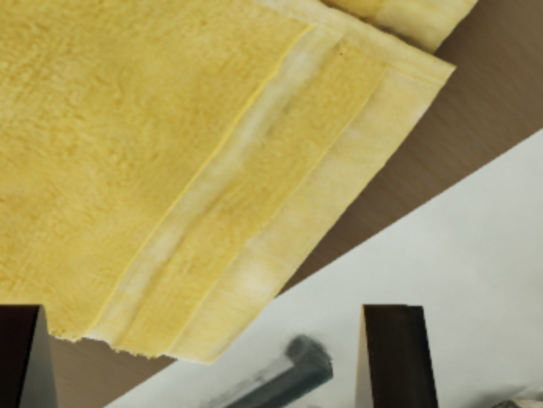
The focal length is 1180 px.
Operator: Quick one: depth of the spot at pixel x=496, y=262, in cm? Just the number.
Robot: 146.4
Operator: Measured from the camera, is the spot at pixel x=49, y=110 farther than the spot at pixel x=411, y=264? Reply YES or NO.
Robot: NO
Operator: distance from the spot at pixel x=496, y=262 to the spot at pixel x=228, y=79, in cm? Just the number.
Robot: 118.6
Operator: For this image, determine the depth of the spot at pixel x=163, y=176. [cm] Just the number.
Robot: 34.1
